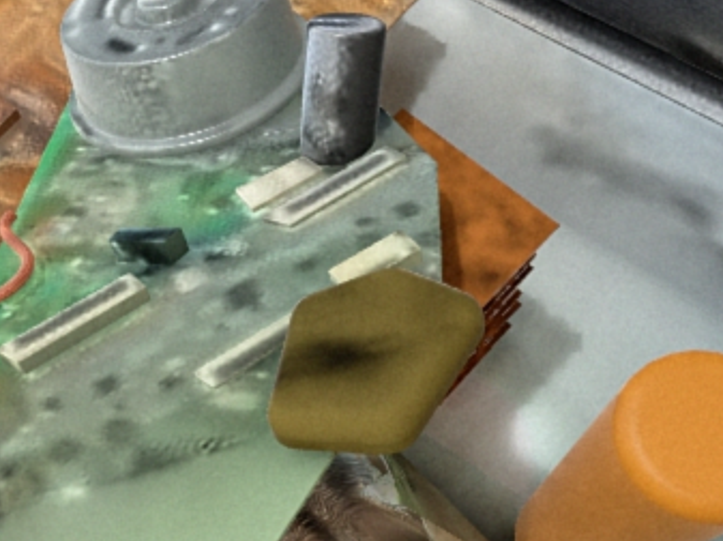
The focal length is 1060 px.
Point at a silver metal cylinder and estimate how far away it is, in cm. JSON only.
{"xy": [174, 56], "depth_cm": 30.6}
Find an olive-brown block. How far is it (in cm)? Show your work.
Pixel: (359, 366)
Opposite edges: (283, 342), (452, 384)
Span in pixels = sqrt((452 - 283)^2 + (384 - 342)^2) = 174 px
Physical span: about 4.0 cm
Distance from the camera = focal length * physical span / span in pixels = 1060 * 4.0 / 174 = 24.4 cm
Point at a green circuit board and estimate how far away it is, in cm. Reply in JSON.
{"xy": [153, 318], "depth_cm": 27.8}
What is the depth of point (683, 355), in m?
0.237
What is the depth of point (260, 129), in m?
0.322
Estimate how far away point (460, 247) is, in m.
0.309
